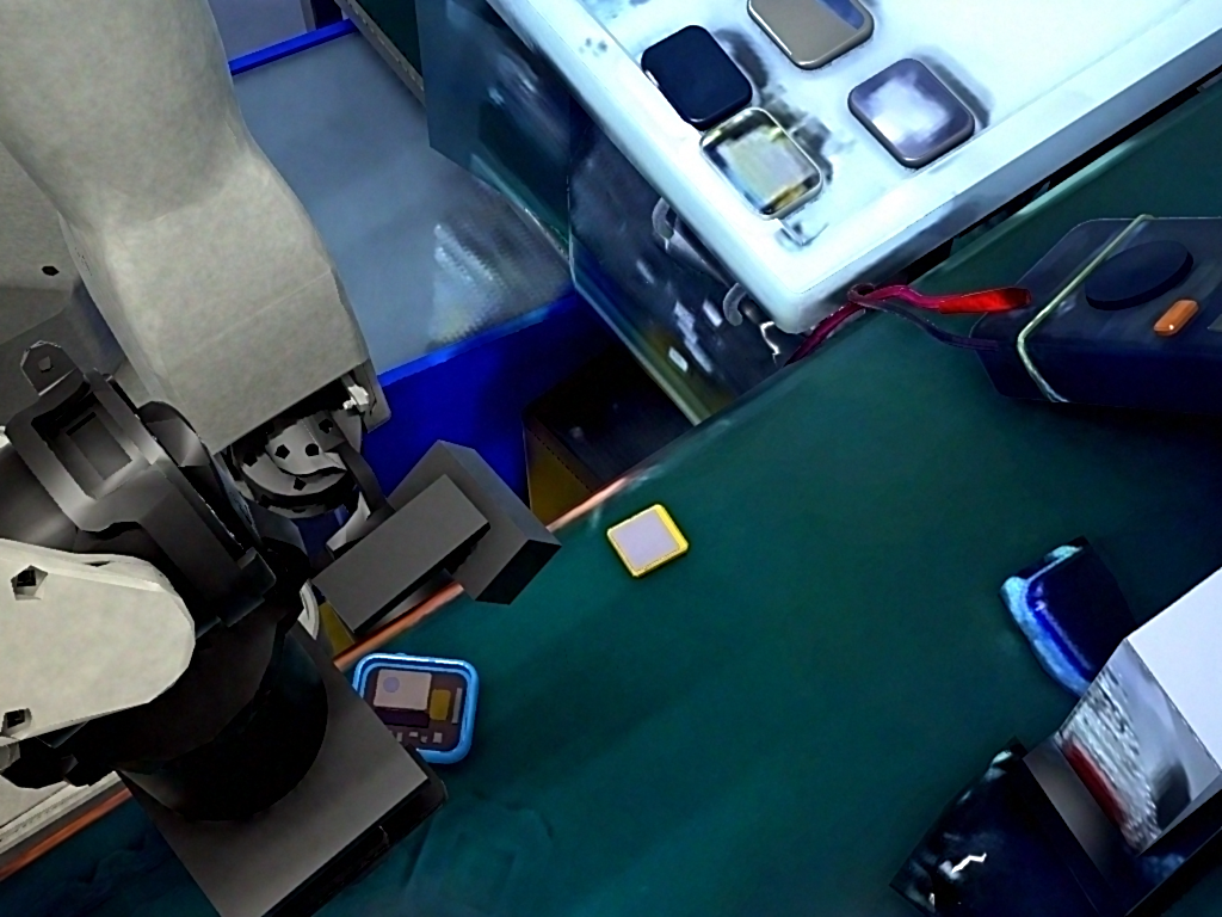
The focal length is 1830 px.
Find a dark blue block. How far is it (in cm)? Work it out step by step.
Position in the image: (1057, 598)
Edges: (1027, 647), (1121, 592)
Size in the image = sqrt((1121 - 1027)^2 + (647 - 592)^2) = 109 px
Real size ≈ 4.3 cm
Distance = focal length * real size / size in the image = 1830 * 4.3 / 109 = 72.2 cm
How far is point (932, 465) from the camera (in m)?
0.73
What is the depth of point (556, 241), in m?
1.24
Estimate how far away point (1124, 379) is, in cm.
66.6
